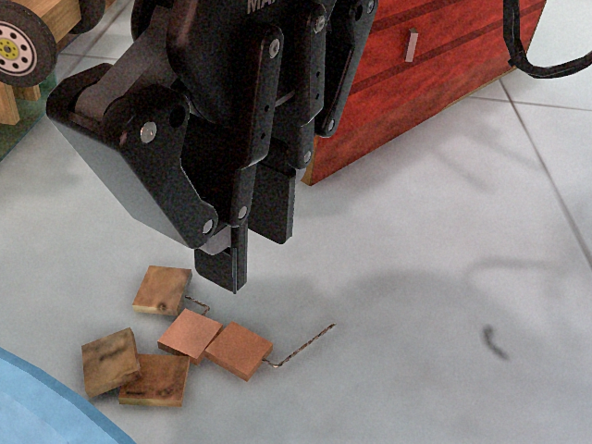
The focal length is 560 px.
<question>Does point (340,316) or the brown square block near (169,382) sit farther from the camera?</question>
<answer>point (340,316)</answer>
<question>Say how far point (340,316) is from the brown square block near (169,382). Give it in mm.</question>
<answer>about 98 mm</answer>
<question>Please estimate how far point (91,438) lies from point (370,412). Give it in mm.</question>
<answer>about 172 mm</answer>
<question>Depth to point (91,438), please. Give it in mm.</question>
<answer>about 115 mm</answer>
